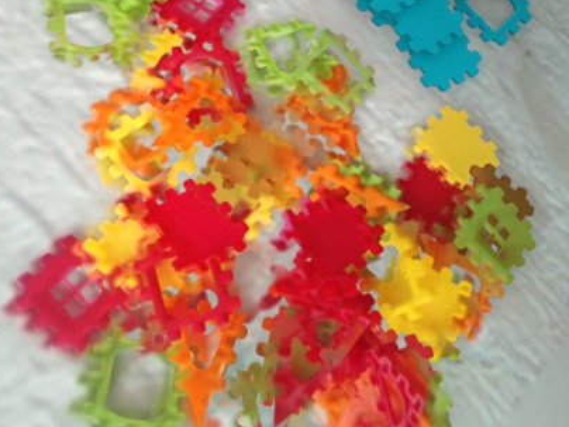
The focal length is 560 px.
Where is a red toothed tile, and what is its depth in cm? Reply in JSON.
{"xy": [347, 229], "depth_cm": 32.9}
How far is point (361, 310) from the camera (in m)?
0.314
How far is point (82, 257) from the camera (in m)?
0.309
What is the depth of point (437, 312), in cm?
32.9
